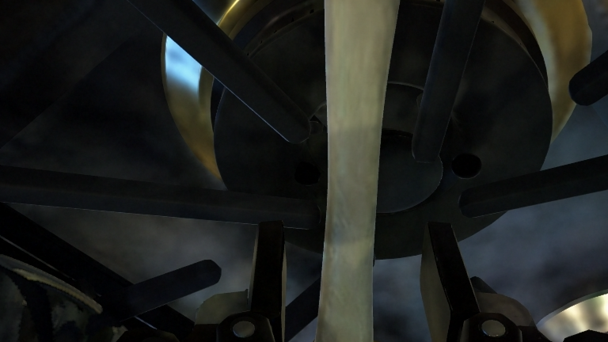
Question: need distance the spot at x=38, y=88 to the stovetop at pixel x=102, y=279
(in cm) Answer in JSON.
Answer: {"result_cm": 7.7}

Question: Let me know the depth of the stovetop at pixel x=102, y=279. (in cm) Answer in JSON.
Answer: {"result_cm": 26.7}

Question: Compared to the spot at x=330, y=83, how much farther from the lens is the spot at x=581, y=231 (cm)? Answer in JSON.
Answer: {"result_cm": 14.7}

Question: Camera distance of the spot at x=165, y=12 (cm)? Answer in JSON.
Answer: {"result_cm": 15.7}

